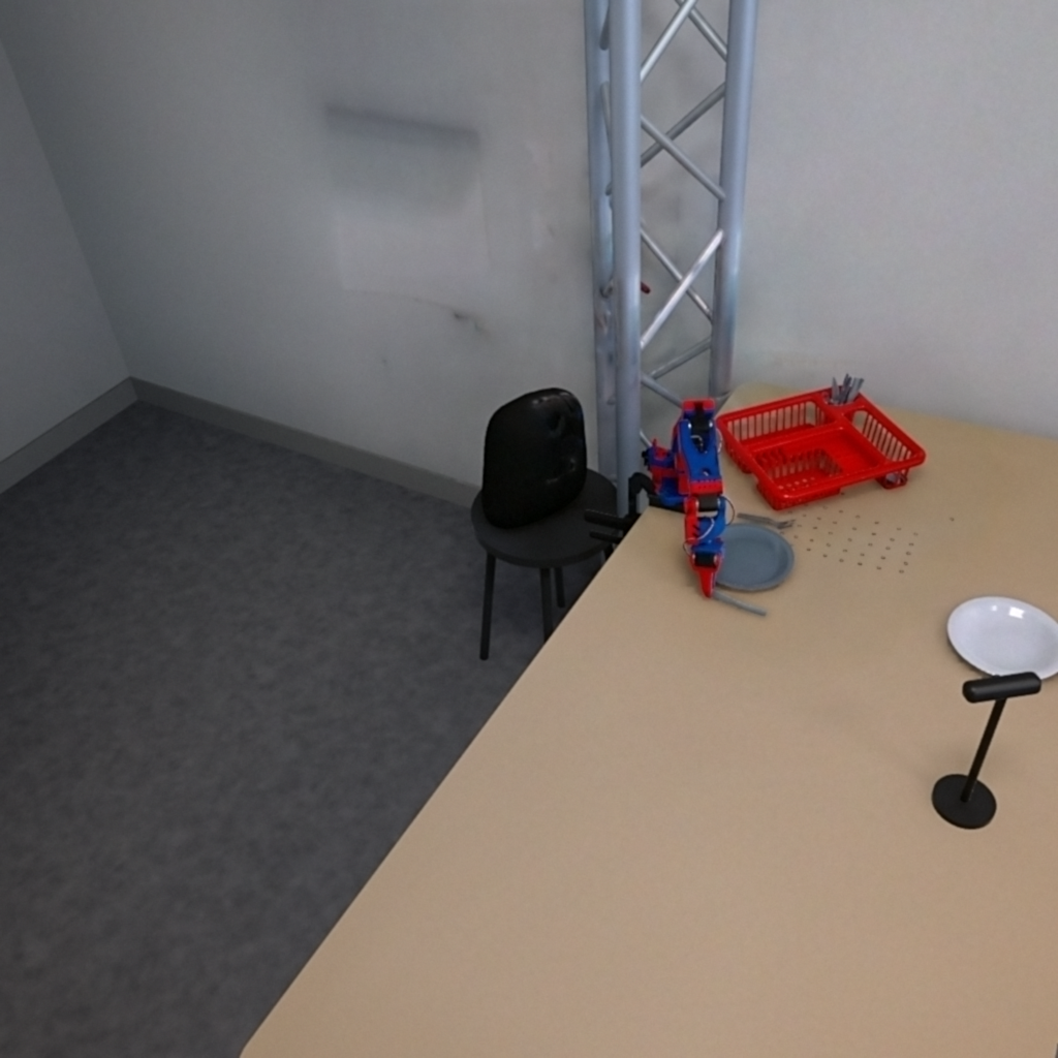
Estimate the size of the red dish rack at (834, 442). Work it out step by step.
Physical size ≈ 30.0 cm
Edge pixels: (738, 467), (900, 428)
Size in the image = √((900 − 738)² + (467 − 428)²) = 167 px
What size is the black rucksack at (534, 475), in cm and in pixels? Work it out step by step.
Physical size ≈ 28.6 cm
Edge pixels: (534, 391), (534, 522)
Size in the image = 522 − 391 = 131 px
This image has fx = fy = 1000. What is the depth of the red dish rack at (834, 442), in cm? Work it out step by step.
Depth = focal length × physical size ÷ size in the image = 1000 × 30.0 ÷ 167 = 179.6 cm
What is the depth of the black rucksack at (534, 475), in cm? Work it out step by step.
Depth = focal length × physical size ÷ size in the image = 1000 × 28.6 ÷ 131 = 218.3 cm
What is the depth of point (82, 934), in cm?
208.0
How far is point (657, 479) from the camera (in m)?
1.835
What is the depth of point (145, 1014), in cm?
194.6
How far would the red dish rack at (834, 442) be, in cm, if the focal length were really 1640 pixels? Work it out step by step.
Depth = focal length × physical size ÷ size in the image = 1640 × 30.0 ÷ 167 = 294.6 cm
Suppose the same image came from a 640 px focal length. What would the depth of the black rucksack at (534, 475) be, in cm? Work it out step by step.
Depth = focal length × physical size ÷ size in the image = 640 × 28.6 ÷ 131 = 139.7 cm
